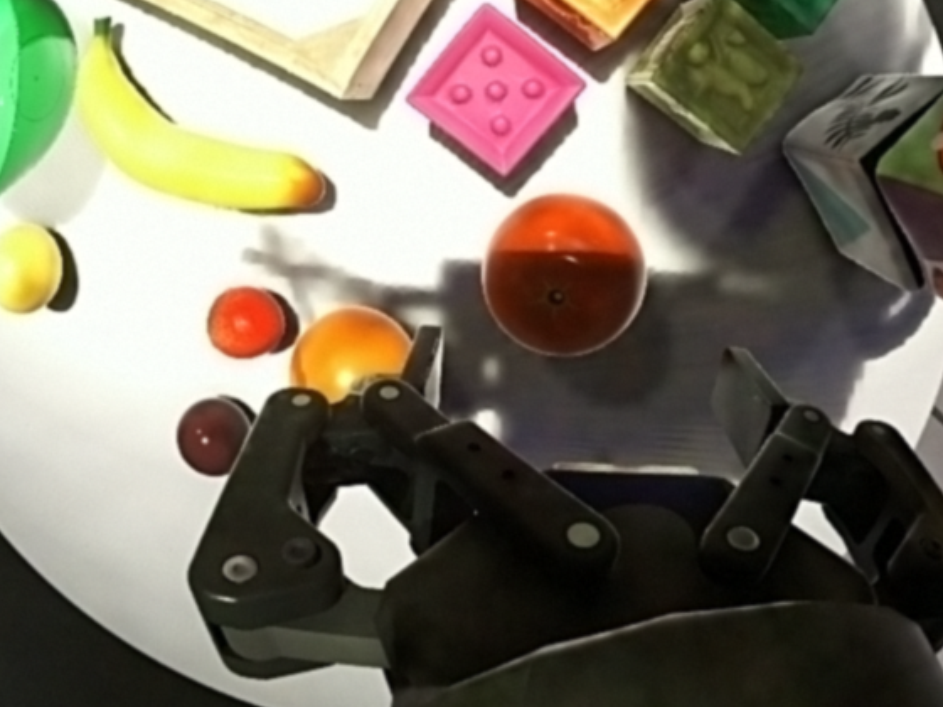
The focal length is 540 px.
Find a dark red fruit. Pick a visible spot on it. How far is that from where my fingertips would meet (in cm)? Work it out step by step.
Where the fingertips would meet: pixel (580, 345), depth ≈ 17.1 cm
Dark red fruit: pixel (544, 298), depth ≈ 22.1 cm
Forward = object depth - fingertip depth = 22.1 - 17.1 = 5.0 cm
Right of the fingertips ≈ -0.5 cm
Down from the fingertips ≈ -1.8 cm
Distance = sqrt(forward^2 + right^2 + down^2) = sqrt(5.0^2 + (-0.5)^2 + (-1.8)^2) = 5.3 cm
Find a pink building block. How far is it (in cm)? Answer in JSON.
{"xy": [485, 68], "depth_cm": 20.1}
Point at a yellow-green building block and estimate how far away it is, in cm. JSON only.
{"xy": [709, 85], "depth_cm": 19.6}
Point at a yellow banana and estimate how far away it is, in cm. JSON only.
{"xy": [250, 172], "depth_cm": 23.9}
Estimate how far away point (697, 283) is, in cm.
28.5
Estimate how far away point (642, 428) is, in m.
0.325
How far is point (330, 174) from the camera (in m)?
0.273
